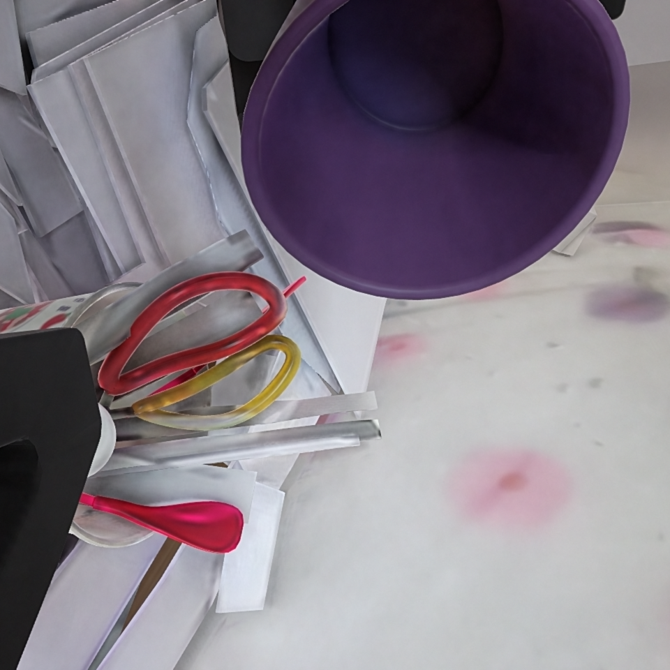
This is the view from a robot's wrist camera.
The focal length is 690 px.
Input: Which way, and how far, should the hand shift sideways to be centered on the red handled scissors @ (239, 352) (meters)? Roughly is fine.
Output: left: 0.09
Input: Say how far the tool tip is from the red plastic spoon @ (200, 519). Answer in meters. Roughly is fine. Just the number.
Output: 0.28
Input: I wonder which is closer to the gripper fingertips, pixel (86, 277) or the purple cup.
Output: purple cup
Input: How far apart are the fingertips and pixel (501, 64) (meters)? Roughly is fine. Just the number.
Output: 0.11
Input: Teleop check — nudging the hand 0.16m forward, would it still be short of pixel (455, 158)? Answer yes or no.
Output: No.
Input: How far does the arm still need to advance before the fingertips are even with the red handled scissors (meters)? Roughly is fine. Just the number.
Output: 0.25
